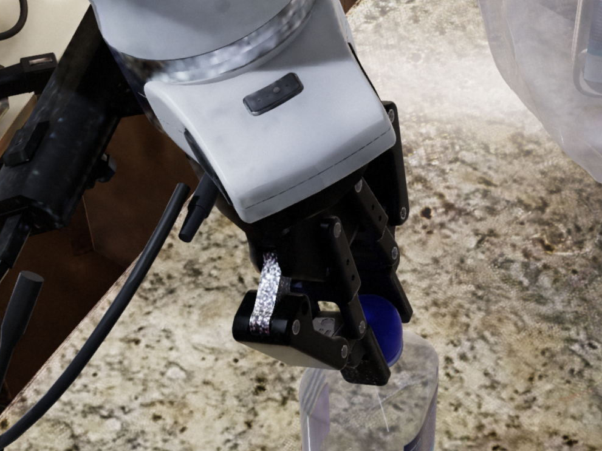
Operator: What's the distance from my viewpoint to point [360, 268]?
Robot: 78.4 cm or so.
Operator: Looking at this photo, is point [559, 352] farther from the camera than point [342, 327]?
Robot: yes
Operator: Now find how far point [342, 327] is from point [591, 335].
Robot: Just about 45.6 cm.
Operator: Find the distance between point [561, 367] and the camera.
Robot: Looks like 114.9 cm.
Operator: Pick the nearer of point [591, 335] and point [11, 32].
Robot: It's point [591, 335].
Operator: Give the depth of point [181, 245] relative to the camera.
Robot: Approximately 122.1 cm.
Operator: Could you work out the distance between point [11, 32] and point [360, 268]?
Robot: The distance is about 63.6 cm.
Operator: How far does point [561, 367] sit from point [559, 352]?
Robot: It comes to 1.2 cm.
